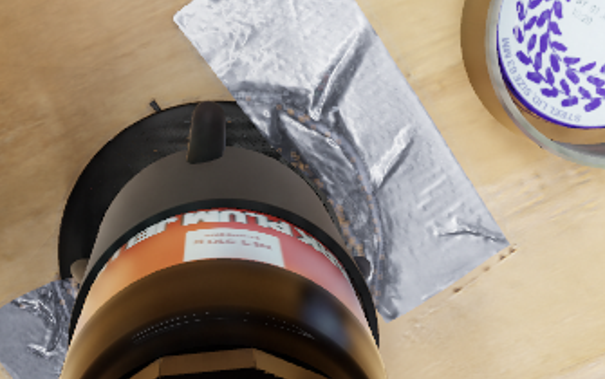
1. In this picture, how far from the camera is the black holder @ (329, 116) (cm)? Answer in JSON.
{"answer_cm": 25.8}
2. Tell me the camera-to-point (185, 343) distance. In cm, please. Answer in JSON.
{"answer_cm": 14.2}
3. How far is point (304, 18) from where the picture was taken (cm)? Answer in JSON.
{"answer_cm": 25.0}
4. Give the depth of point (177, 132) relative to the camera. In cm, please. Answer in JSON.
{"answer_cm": 24.9}
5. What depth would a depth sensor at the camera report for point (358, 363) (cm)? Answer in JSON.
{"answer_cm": 15.4}
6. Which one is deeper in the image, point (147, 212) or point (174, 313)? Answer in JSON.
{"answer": "point (147, 212)"}
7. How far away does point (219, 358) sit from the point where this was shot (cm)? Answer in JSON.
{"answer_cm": 13.5}
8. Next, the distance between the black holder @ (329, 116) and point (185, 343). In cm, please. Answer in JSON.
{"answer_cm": 13.0}
